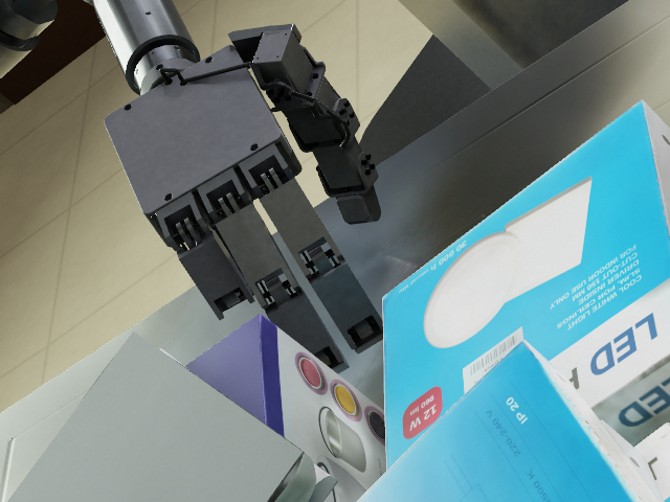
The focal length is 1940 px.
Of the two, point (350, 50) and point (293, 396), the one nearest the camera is point (293, 396).
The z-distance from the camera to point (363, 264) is 1.3 meters.
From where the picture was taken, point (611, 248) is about 0.9 meters away.
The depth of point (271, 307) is 1.1 meters.
